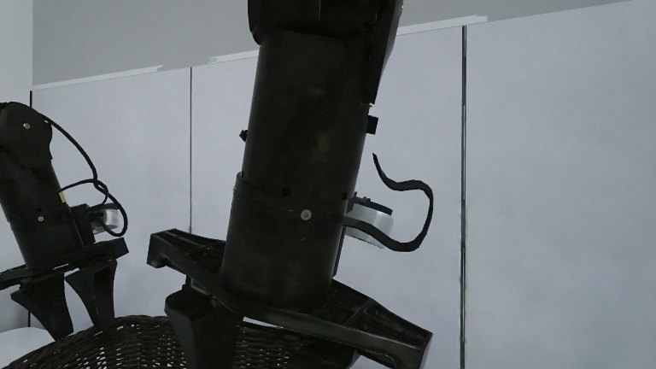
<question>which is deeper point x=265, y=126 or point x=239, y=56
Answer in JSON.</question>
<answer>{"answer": "point x=239, y=56"}</answer>
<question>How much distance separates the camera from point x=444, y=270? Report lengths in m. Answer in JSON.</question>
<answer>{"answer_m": 0.492}</answer>
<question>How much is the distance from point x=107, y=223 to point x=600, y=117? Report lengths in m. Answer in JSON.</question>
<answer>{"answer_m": 0.562}</answer>
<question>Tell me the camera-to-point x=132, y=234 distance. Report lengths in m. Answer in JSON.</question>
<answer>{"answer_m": 0.716}</answer>
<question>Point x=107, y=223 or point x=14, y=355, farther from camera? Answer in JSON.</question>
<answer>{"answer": "point x=14, y=355"}</answer>
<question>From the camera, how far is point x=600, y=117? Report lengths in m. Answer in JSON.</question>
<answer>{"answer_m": 0.427}</answer>
